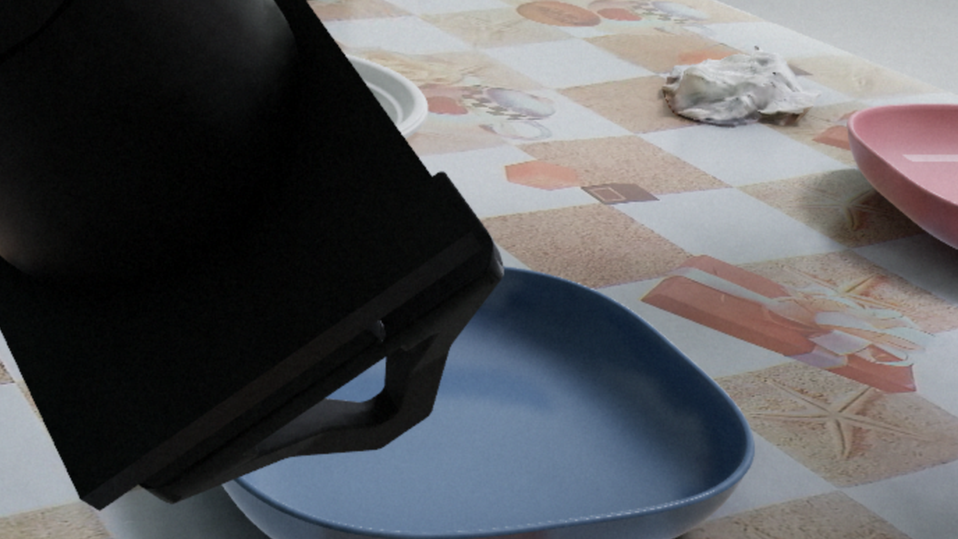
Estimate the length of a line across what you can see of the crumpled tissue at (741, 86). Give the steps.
Physical span ~ 6.4 cm
Opposite edges: (662, 90), (801, 83)
Apparent span = sqrt((801 - 662)**2 + (90 - 83)**2) = 139 px
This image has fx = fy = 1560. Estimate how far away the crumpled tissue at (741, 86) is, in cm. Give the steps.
Distance from the camera = focal length * physical span / apparent span = 1560 * 6.4 / 139 = 71.8 cm
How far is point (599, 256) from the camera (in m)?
0.572
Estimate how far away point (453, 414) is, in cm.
45.0
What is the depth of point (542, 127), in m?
0.704
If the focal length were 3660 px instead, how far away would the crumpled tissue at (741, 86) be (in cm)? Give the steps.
Distance from the camera = focal length * physical span / apparent span = 3660 * 6.4 / 139 = 168.5 cm
